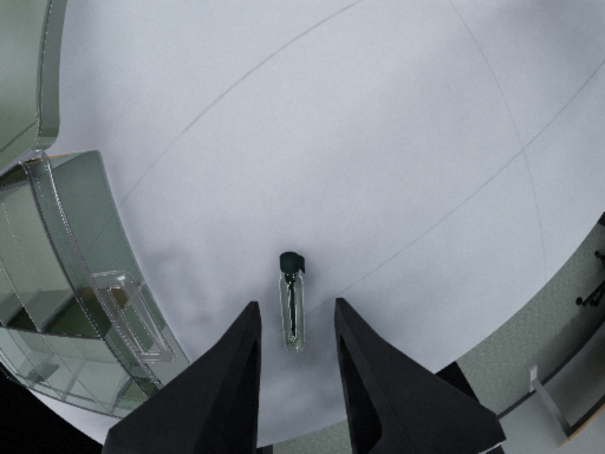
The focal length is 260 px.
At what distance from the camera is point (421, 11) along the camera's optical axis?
0.230 ft

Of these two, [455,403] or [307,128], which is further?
[307,128]

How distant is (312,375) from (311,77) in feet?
0.48

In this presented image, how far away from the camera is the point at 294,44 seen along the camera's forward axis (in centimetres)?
7.6

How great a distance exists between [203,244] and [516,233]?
0.15 m

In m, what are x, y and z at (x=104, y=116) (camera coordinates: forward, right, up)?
(0.079, -0.079, 0.044)

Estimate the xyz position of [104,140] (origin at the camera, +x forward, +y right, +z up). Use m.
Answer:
(0.082, -0.080, 0.035)

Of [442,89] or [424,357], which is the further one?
[424,357]

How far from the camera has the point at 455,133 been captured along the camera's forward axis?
89 mm

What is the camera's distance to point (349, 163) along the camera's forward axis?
93 millimetres

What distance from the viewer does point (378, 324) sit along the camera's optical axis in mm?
122

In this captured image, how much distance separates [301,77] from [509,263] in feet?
0.46

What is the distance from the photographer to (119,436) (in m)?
0.03

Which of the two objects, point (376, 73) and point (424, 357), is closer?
point (376, 73)

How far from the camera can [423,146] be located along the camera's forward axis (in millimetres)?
91

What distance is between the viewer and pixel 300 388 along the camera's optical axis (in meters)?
0.14

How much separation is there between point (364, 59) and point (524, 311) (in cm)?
157.7
